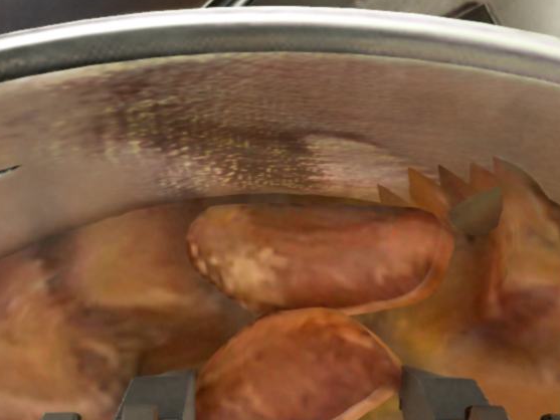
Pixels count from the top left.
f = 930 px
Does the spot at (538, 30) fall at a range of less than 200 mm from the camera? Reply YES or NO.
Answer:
NO.
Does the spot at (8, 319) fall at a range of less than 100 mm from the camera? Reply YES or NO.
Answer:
NO.
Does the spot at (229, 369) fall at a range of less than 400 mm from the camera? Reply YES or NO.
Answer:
YES.
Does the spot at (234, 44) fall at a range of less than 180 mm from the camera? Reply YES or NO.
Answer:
YES.
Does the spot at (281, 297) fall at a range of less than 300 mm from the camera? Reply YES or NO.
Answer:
YES.
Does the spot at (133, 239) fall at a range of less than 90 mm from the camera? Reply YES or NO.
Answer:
NO.
